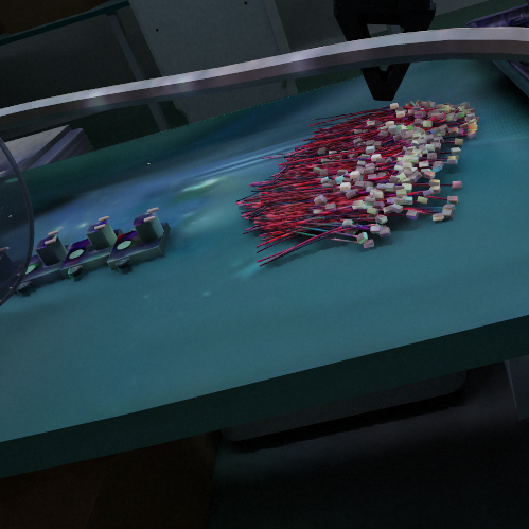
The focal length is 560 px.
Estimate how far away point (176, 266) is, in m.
0.353
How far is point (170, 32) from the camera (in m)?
0.814
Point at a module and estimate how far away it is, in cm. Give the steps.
Position in the image: (100, 248)
Edge pixels: (69, 276), (112, 230)
Apparent span = √((112 − 69)² + (276 − 230)²) = 63 px
Real span ≈ 4.0 cm
Depth = focal length × real span / apparent span = 560 × 4.0 / 63 = 35.6 cm
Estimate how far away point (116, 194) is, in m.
0.488
